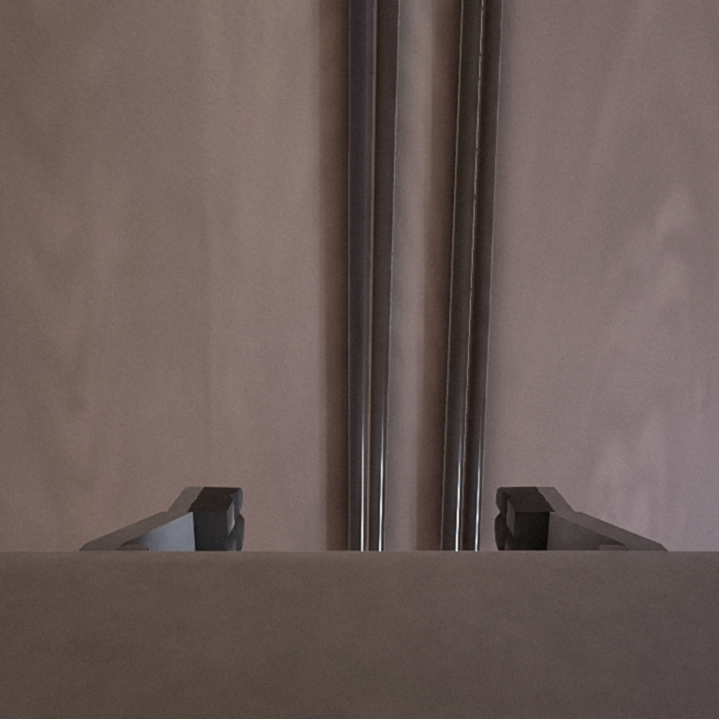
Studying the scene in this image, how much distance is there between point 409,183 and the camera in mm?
250

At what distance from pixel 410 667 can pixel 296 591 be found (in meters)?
0.022

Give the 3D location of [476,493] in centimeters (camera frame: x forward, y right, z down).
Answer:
(26.9, 5.8, 6.7)

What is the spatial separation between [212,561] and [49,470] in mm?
228

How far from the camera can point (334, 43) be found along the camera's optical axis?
0.238m

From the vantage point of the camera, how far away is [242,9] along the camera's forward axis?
0.769 ft

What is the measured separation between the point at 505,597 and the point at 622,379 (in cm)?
21.9

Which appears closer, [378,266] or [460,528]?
[378,266]

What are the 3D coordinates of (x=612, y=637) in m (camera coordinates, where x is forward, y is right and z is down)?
(0.073, 0.035, 0.038)

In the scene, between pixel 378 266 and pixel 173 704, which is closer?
pixel 173 704

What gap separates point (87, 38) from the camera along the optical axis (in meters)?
0.236

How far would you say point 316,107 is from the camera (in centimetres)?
24.3

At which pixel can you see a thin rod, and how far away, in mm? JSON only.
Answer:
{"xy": [474, 51], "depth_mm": 231}

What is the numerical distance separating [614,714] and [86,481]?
0.899ft

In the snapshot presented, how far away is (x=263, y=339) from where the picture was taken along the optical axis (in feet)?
0.862

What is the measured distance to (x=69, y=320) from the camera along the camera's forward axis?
0.259 meters

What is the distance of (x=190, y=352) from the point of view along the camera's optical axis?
0.864 ft
